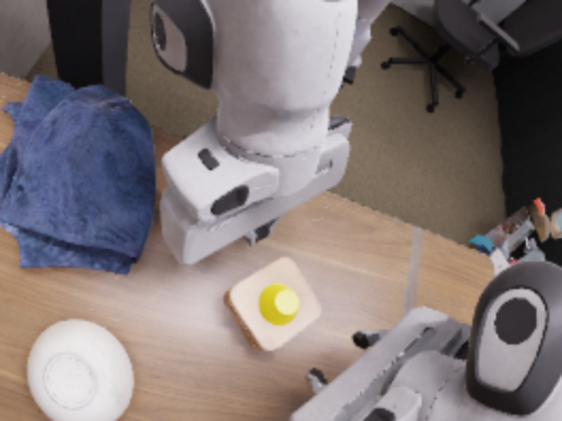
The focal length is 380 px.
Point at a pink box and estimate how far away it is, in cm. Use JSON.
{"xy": [256, 328], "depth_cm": 44.6}
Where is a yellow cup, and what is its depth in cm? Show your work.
Location: (277, 313)
Endpoints: (264, 289), (293, 318)
Span in the image = sqrt((293 - 264)**2 + (318 - 289)**2) = 41 px
Real span ~ 5.1 cm
Depth = focal length * real span / span in the image = 380 * 5.1 / 41 = 47.3 cm
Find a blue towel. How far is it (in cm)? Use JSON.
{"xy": [56, 154], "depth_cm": 38.6}
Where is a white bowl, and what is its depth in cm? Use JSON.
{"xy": [64, 366], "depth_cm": 32.1}
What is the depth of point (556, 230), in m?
1.44
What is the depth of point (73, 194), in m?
0.39
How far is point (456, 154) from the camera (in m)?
2.16
